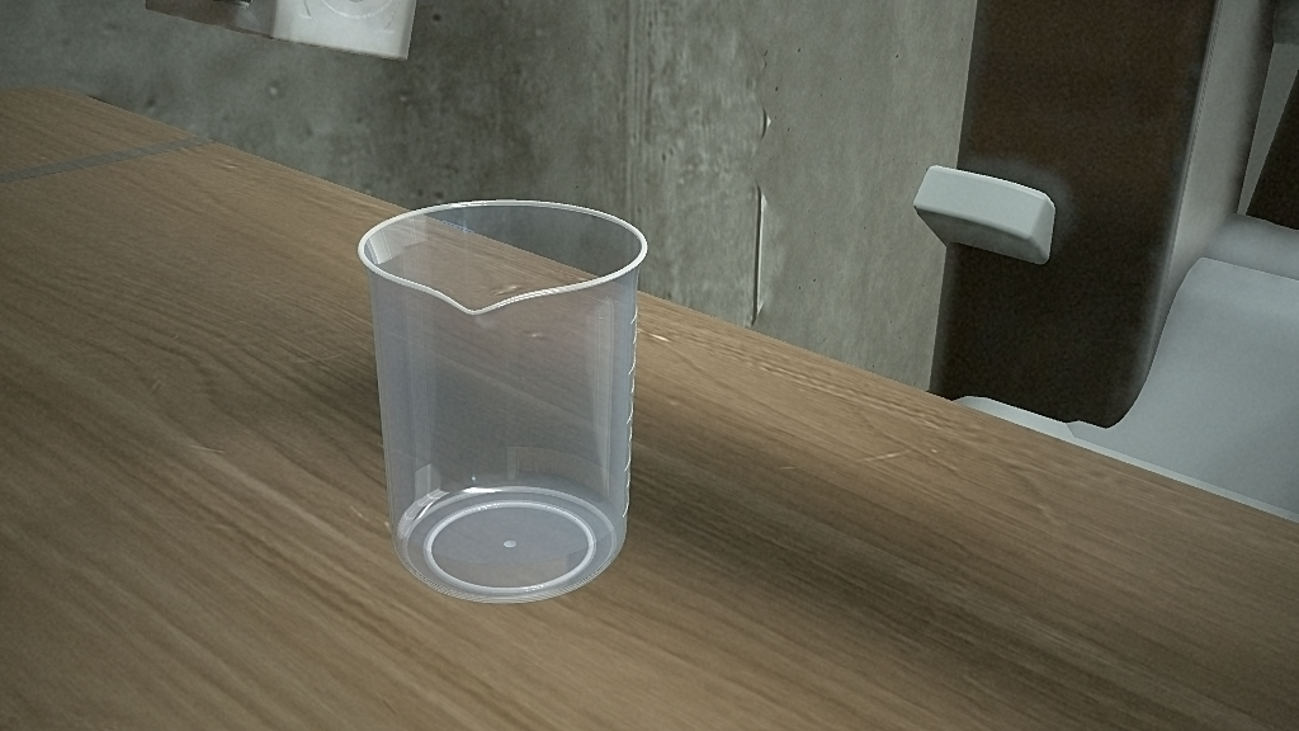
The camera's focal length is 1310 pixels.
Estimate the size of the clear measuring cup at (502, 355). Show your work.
Actual size: about 11.5 cm
Endpoints: (502, 200), (502, 602)
Size in pixels = 602 - 200 = 402 px
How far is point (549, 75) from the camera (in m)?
1.309
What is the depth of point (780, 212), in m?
1.682
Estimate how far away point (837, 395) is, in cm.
48.5
